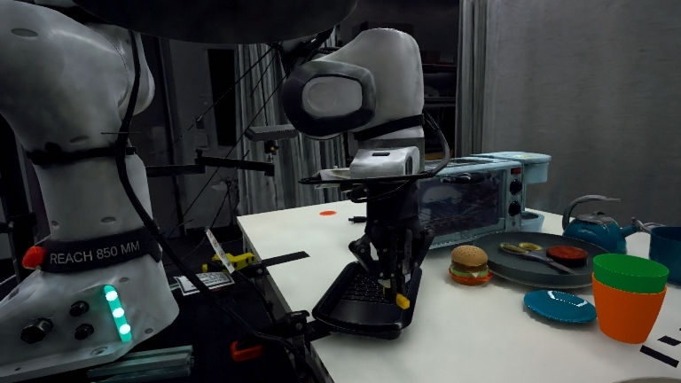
Operator: How far is the point at <473, 252> from me, looking through this camera in centimetres? A rough figure will do.
Robot: 64 cm
Operator: How far is the teal kettle at pixel <614, 237> from me, looking through this camera in centimetres? A rough figure will do.
Robot: 72 cm
Operator: How far is the orange cup at pixel <628, 312> from me, looking through this camera in centimetres? A rough figure will do.
Robot: 44 cm
Operator: How far is the hamburger toy at pixel <466, 270> from me, looking through this camera in centimetres? A rough figure will do.
Robot: 64 cm
Operator: How far is the scissors at pixel <513, 251> from me, looking through this camera in centimetres? A rough figure will do.
Robot: 75 cm
